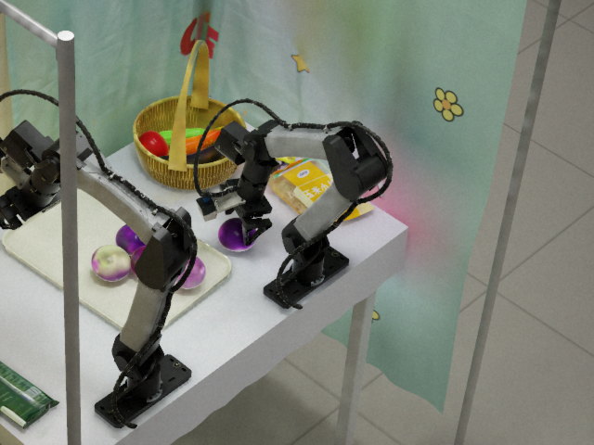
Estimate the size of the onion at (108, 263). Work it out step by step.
True size ≈ 8.1 cm
Edge pixels: (90, 263), (130, 263)
Apparent size = 130 - 90 = 40 px
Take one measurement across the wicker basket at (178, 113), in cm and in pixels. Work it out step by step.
True size ≈ 31.9 cm
Edge pixels: (155, 180), (205, 42)
Apparent size = √((205 - 155)² + (180 - 42)²) = 147 px
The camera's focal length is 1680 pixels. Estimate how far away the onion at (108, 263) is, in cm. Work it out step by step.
Distance = focal length · true size / apparent size = 1680 · 8.1 / 40 = 340.2 cm
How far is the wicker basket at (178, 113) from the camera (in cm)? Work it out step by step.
Distance = focal length · true size / apparent size = 1680 · 31.9 / 147 = 364.6 cm
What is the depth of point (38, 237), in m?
3.498
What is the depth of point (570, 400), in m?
4.280
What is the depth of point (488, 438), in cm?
416.5
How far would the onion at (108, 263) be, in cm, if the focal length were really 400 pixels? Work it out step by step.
Distance = focal length · true size / apparent size = 400 · 8.1 / 40 = 81.0 cm
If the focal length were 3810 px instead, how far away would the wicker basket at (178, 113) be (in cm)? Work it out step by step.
Distance = focal length · true size / apparent size = 3810 · 31.9 / 147 = 826.8 cm
